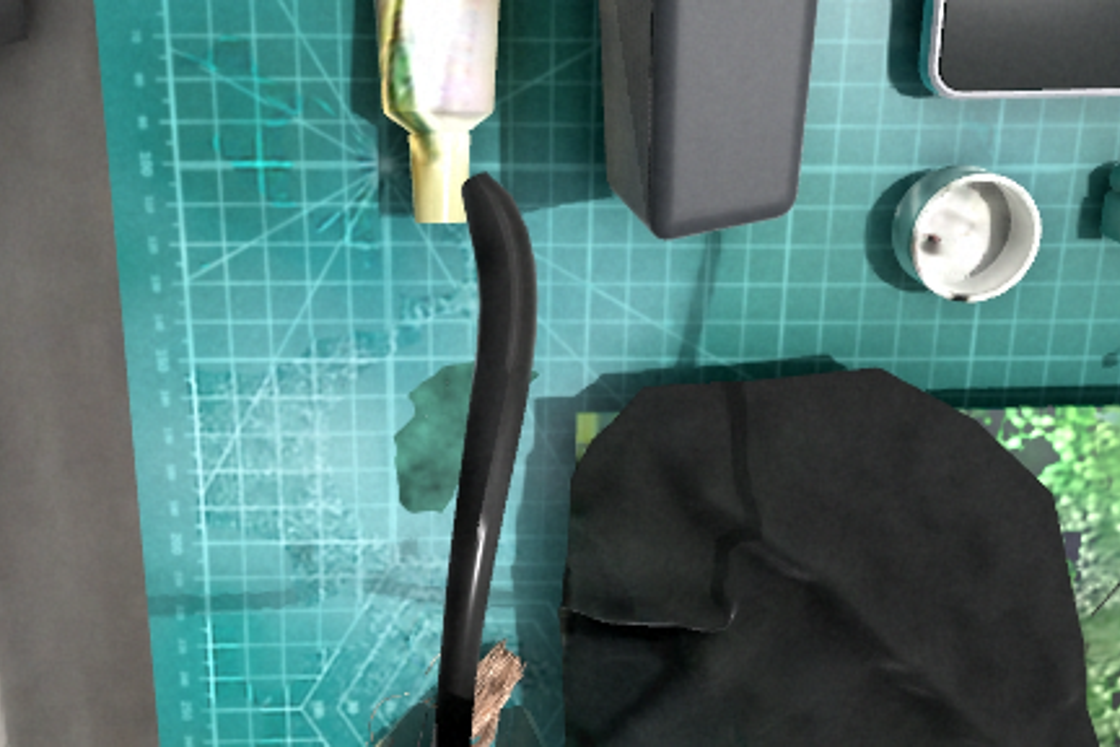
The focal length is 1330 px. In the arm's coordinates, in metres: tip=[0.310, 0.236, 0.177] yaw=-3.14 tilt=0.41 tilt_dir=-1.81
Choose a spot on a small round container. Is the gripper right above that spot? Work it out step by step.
Small round container: pixel (952, 219)
Going straight down, the gripper lands at: (431, 257)
Error right in the image: about 0.128 m
Error up in the image: about 0.012 m
Image right, in the arm's axes = (cos(yaw), sin(yaw)) = (cos(-3.14), sin(-3.14)) = (-1.000, -0.002)
Image up, in the arm's axes = (-sin(yaw), cos(yaw)) = (0.002, -1.000)
Move = error right * image right + error up * image up = 0.128 * (-1.000, -0.002) + 0.012 * (0.002, -1.000) = (-0.128, -0.012) m
New position = tip + move = (0.310, 0.236) + (-0.128, -0.012) = (0.182, 0.224) m
Length of the move = sqrt((-0.128)^2 + (-0.012)^2) = 0.129 m
Lined up (within 0.02 m)? 0.129 >= 0.02, so no
